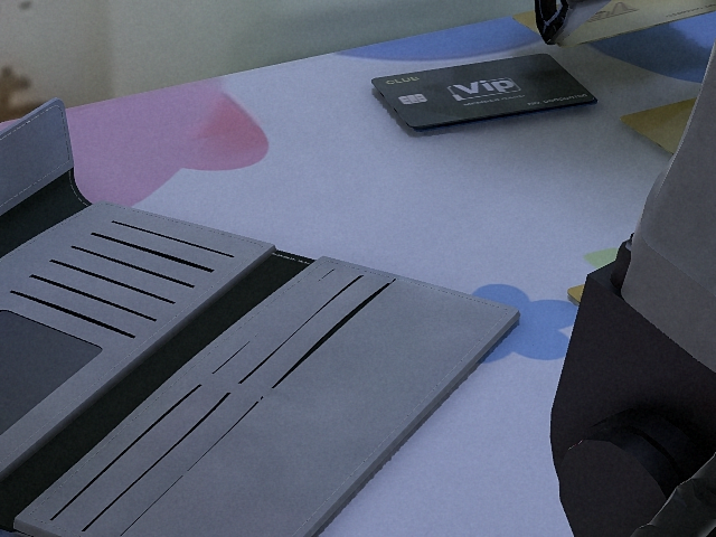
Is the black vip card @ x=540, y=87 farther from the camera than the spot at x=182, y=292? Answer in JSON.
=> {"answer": true}
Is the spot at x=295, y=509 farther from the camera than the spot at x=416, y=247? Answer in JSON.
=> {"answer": false}
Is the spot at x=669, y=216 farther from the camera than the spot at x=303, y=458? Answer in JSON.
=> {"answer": false}
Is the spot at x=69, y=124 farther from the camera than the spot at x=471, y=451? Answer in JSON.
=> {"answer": true}
